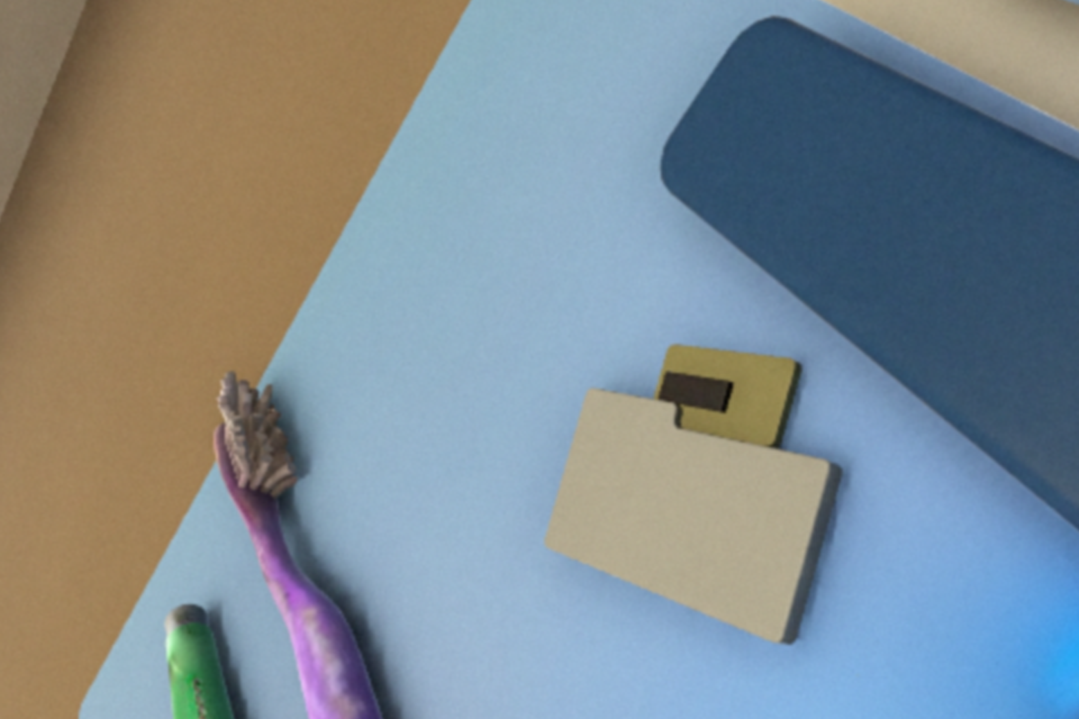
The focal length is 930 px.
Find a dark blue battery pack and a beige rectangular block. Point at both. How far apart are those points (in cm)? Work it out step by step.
Dark blue battery pack: at (1005, 255), depth ≈ 8.0 cm
Beige rectangular block: at (715, 502), depth ≈ 11.2 cm
Difference across the image ≈ 3.0 cm
Depth difference = 11.2 - 8.0 = 3.2 cm
Total distance = √(difference across the image² + depth difference²) = √(3.0² + 3.2²) = 4.4 cm
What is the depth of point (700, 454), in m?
0.115
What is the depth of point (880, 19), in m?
0.115
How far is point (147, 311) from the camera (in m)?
0.321
